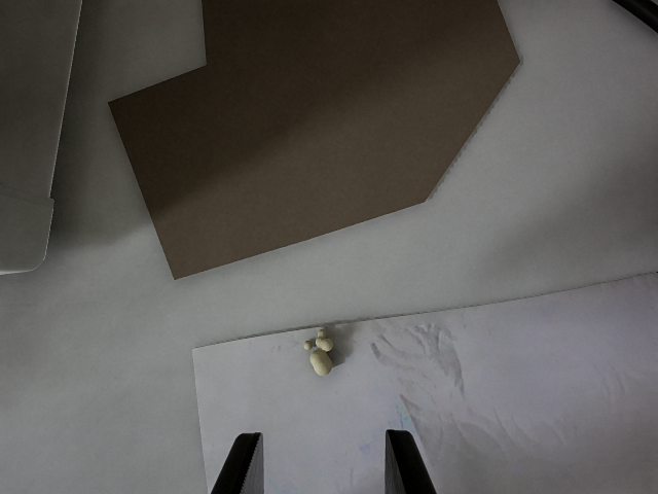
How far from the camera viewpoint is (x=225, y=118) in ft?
0.47

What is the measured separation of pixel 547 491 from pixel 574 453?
0.02m

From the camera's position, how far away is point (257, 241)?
13.4 centimetres

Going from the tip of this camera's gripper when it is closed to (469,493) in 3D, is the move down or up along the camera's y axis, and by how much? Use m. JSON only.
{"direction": "down", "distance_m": 0.054}

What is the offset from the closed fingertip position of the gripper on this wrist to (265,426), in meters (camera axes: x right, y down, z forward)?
(-0.028, 0.026, 0.052)

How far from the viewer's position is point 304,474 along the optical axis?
0.395 feet

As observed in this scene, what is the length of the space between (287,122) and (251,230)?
6.1cm

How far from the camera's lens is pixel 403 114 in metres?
0.14

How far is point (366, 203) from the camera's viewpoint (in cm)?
13.7

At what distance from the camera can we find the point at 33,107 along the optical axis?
0.374ft

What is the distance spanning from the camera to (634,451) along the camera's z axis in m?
0.12

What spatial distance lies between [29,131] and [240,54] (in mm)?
103

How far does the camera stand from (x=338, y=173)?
0.455 ft

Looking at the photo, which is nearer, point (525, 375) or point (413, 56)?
point (525, 375)

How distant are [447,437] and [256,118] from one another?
18.4cm

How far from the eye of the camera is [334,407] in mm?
124

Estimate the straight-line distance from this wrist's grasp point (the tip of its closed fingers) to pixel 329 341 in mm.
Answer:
53

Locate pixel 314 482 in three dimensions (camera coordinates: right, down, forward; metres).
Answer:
(-0.007, 0.107, 0.120)

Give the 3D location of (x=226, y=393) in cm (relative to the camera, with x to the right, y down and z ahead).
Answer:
(-4.8, 6.9, 12.5)

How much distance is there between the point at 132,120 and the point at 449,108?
0.17m

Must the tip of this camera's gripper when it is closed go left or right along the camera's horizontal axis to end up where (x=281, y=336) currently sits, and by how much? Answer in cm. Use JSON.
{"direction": "left", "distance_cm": 2.2}

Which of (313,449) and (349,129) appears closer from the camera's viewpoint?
(313,449)

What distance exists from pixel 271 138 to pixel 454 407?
0.527 feet

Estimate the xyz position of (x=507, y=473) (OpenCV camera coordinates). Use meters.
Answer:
(0.081, 0.103, 0.120)
